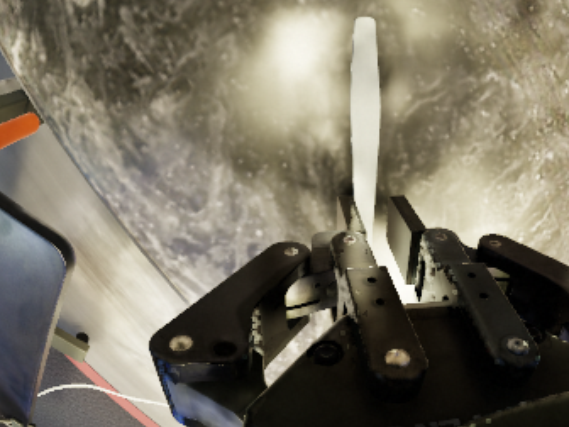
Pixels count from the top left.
- Tell me if pixel <83, 368> is farther away than pixel <320, 102>. Yes or no?
- yes
- 8.6 cm — is pixel <507, 56> closer than that to the camera? Yes or no?
- no
- what is distance of pixel <44, 102> to the camera
- I'd estimate 15.2 cm.
- Looking at this photo, what's the depth of pixel <190, 41>?
- Depth: 14.1 cm.
